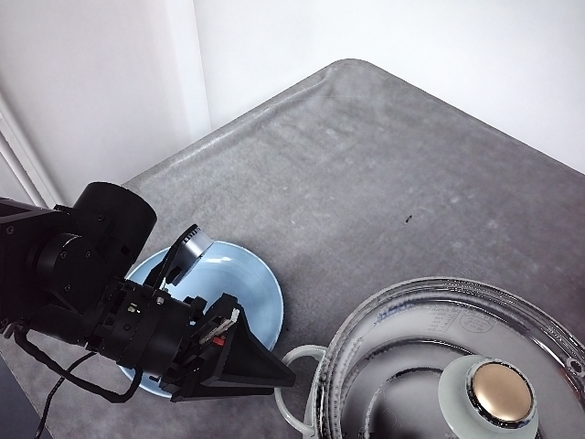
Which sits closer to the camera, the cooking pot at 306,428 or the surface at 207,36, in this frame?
The cooking pot at 306,428.
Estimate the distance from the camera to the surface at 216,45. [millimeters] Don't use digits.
One thousand two hundred twenty-one millimetres.
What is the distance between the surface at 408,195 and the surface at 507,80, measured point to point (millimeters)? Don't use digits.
Two hundred fifty-nine millimetres.
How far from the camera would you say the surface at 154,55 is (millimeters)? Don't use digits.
One thousand one hundred ninety-two millimetres.
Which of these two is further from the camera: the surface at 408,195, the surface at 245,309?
The surface at 408,195.
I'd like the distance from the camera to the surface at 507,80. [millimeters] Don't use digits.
Six hundred ninety-three millimetres.
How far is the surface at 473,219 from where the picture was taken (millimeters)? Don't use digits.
Six hundred twenty-three millimetres.
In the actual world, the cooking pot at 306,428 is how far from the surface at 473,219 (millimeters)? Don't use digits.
Four hundred sixteen millimetres.
